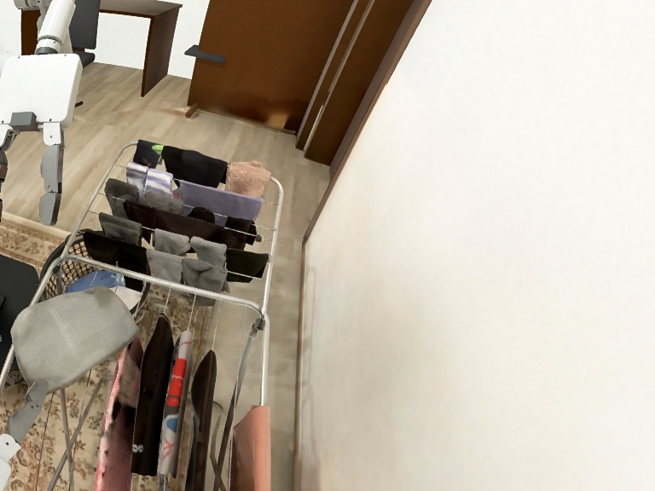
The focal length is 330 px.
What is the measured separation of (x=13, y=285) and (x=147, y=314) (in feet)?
2.040

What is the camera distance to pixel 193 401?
0.600 metres

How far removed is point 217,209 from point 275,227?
0.188 meters

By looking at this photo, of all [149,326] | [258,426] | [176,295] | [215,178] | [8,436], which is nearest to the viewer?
[8,436]

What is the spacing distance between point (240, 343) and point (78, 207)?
1.201 meters

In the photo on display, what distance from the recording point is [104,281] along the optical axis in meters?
1.217

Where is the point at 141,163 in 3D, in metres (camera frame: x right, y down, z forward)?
(-0.566, -0.250, 0.888)

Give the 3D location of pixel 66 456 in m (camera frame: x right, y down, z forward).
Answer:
(-0.757, 0.611, 0.620)

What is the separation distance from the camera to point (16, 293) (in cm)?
86.7

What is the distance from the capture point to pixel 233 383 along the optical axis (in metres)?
1.296

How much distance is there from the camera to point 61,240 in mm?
1343

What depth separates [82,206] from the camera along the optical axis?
1525 mm

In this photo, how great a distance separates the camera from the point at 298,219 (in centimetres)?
210.5

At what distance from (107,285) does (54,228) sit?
58.8 cm

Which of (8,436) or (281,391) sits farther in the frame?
(281,391)

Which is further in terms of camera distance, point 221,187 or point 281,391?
point 221,187

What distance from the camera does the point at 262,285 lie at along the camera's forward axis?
168.2 cm

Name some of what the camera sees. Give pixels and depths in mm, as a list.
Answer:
- gray cloth (79,327): 505 mm
- white red printed garment (176,400): 553 mm
- dark garment (204,372): 628 mm
- metal drying rack (57,269): 574 mm
